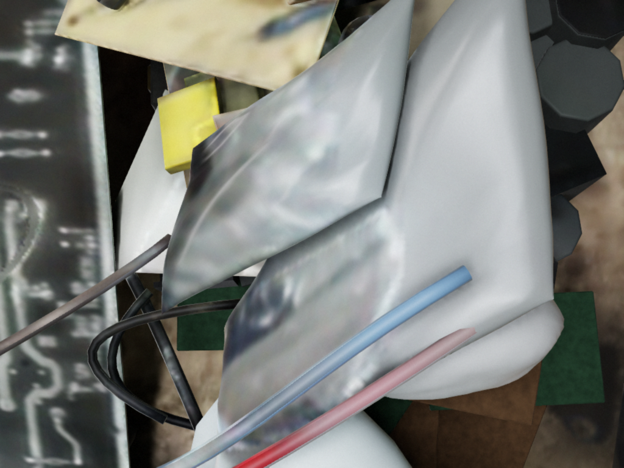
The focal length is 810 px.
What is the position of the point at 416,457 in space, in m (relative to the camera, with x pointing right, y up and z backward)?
(0.035, -0.075, -0.270)

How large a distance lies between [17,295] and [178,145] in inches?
3.30

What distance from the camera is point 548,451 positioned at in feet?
1.032

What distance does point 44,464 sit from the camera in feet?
0.928

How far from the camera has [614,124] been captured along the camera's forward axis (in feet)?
1.108

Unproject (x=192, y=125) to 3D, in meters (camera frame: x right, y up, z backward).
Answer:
(-0.034, 0.030, -0.227)

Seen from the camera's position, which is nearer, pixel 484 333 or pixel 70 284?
pixel 484 333

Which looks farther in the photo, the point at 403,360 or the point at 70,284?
the point at 70,284

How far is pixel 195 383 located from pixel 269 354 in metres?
0.139

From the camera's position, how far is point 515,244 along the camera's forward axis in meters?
0.169

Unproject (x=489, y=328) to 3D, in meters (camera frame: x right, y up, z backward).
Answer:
(0.037, -0.020, -0.169)

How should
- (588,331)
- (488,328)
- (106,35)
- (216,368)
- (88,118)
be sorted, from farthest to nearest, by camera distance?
(216,368), (588,331), (88,118), (106,35), (488,328)

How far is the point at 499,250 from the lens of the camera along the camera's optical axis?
0.169 meters

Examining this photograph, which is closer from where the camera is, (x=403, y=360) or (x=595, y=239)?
(x=403, y=360)

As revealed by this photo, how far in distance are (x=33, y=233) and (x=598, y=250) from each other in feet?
0.711

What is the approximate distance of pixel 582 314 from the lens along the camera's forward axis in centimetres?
27.2

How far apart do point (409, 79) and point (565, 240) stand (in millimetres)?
111

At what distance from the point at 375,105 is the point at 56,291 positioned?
14.0 cm

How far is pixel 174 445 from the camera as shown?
31.7 cm

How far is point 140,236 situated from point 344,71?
0.114 meters

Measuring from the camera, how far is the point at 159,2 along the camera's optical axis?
0.208 meters

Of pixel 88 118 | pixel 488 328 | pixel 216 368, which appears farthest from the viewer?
pixel 216 368

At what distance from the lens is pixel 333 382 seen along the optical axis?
179 mm
